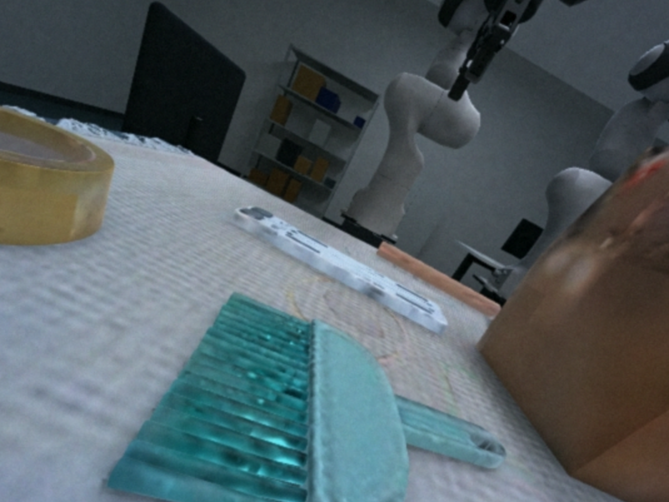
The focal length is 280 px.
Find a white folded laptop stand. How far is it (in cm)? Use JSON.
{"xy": [438, 322], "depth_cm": 32.1}
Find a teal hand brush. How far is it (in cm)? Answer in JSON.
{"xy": [358, 471], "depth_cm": 11.7}
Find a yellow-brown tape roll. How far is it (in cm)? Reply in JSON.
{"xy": [18, 190], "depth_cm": 13.8}
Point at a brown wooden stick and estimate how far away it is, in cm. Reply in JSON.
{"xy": [405, 259], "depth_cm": 52.7}
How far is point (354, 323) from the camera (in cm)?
25.3
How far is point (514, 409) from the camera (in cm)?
25.2
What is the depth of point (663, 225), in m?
0.216
